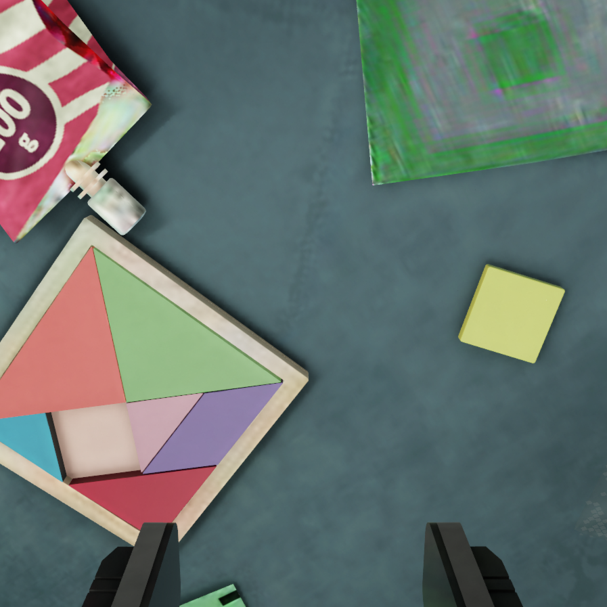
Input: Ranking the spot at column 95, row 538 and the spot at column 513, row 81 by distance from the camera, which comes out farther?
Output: the spot at column 95, row 538
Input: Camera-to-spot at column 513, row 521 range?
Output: around 36.1 cm
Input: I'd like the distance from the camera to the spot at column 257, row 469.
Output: around 35.5 cm
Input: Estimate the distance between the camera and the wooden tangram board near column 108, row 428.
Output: around 34.6 cm
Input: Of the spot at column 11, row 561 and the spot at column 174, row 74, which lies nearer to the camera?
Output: the spot at column 174, row 74
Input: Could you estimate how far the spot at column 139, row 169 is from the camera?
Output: around 32.0 cm
